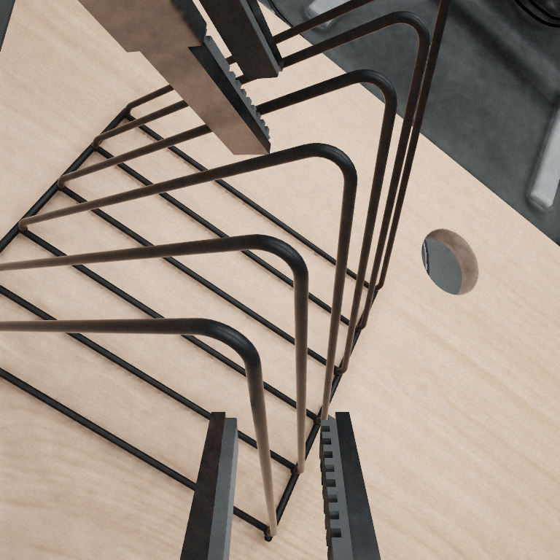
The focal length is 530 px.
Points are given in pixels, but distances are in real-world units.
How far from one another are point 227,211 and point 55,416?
147mm

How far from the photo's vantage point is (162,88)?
277mm

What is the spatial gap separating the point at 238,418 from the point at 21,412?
10.5 cm

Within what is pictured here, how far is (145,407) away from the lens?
26.5 cm

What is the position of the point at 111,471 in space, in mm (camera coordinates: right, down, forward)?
(-79, 90, 250)

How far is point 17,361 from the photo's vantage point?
0.249 m

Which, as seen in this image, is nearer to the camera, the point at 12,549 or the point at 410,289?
the point at 12,549

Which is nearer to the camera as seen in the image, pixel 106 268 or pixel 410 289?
pixel 106 268

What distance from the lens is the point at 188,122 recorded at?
33.0cm

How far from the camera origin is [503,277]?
15.66 inches

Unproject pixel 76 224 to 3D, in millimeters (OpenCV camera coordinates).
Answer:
(-107, -29, 281)

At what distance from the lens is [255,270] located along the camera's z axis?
1.034ft

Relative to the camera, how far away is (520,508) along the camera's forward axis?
1.103 feet

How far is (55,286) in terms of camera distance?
0.267 meters

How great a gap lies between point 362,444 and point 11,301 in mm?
202

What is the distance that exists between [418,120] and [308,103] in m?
0.168

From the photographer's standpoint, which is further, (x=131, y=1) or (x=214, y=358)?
(x=214, y=358)

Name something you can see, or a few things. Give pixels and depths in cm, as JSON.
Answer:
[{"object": "black wire rack", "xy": [257, 381], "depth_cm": 11.3}]
